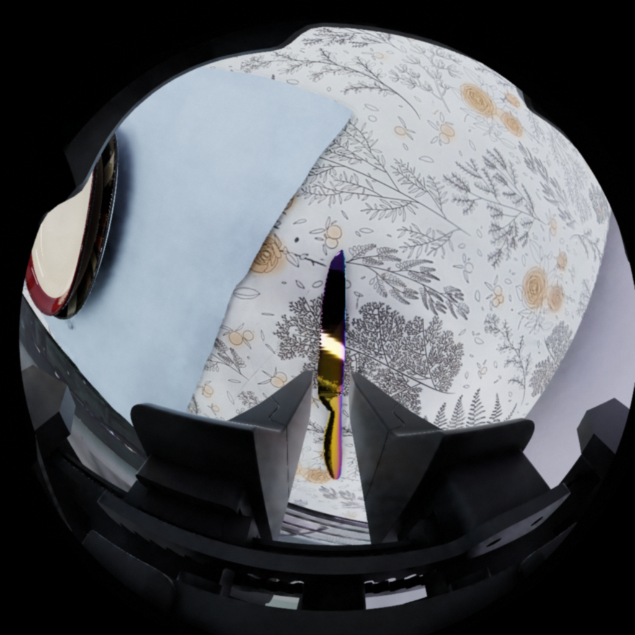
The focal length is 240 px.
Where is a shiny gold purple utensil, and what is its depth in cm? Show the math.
Location: (335, 344)
Edges: (318, 364), (344, 365)
Size in the image = √((344 - 318)² + (365 - 364)²) = 26 px
Actual size ≈ 2.0 cm
Depth = focal length · actual size / size in the image = 240 · 2.0 / 26 = 18.5 cm
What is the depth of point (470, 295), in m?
0.160
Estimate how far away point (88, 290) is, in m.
0.140
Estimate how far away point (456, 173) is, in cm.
13.7
